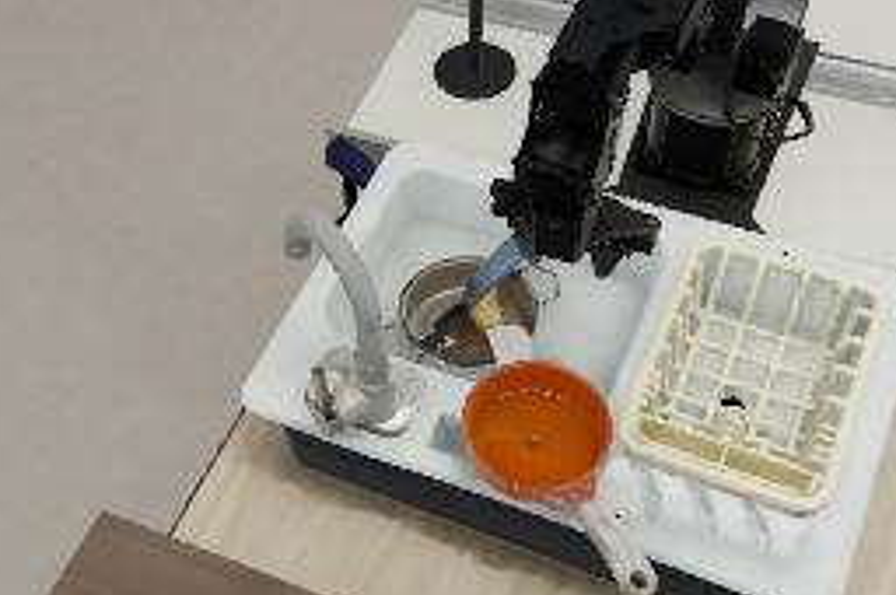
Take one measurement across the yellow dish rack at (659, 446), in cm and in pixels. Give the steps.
Physical span ≈ 13.1 cm
Opposite edges: (651, 339), (856, 408)
Span in the image = √((856 - 651)² + (408 - 339)²) = 216 px
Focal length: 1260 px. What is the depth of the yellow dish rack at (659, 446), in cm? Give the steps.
Distance from the camera = focal length × physical span / span in the image = 1260 × 13.1 / 216 = 76.4 cm
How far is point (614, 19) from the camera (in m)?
0.632
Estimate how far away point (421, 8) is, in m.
1.206
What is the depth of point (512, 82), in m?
1.131
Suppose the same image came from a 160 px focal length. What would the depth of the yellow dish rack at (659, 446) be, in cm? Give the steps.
Distance from the camera = focal length × physical span / span in the image = 160 × 13.1 / 216 = 9.7 cm
